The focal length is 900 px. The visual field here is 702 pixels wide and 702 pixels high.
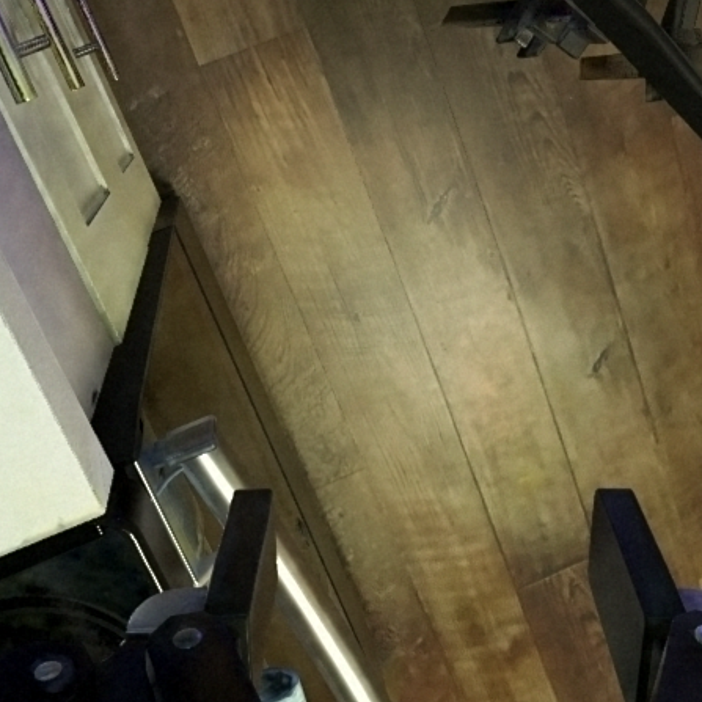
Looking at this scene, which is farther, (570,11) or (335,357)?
(335,357)

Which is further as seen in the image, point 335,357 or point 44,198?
point 335,357

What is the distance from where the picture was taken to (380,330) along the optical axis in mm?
1332

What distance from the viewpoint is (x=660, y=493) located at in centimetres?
149.8

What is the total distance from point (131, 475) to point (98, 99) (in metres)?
0.642

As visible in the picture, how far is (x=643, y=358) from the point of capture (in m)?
1.414

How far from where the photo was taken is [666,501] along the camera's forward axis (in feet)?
4.936

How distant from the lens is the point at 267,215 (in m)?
1.254

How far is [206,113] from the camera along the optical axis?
119.9cm

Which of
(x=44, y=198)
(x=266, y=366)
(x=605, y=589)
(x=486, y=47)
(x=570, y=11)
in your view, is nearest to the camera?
(x=605, y=589)

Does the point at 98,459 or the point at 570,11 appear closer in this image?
the point at 98,459

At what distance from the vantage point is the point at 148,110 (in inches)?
46.72

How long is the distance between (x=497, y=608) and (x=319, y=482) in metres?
0.389

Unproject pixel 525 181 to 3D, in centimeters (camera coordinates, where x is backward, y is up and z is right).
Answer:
(-129.4, 24.7, 25.5)

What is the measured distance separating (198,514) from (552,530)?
1094 mm

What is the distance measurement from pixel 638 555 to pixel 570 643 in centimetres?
152.4

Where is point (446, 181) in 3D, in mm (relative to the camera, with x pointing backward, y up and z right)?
(-1277, 243, 138)

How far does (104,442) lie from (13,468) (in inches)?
3.78

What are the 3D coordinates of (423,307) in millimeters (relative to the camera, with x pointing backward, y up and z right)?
(-1331, 66, 108)

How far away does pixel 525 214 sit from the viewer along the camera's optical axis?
1310 mm

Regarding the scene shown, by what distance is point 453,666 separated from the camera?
153.9cm

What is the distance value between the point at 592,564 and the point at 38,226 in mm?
404

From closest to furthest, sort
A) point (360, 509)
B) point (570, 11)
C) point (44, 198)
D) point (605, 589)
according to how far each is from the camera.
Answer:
point (605, 589) < point (570, 11) < point (44, 198) < point (360, 509)
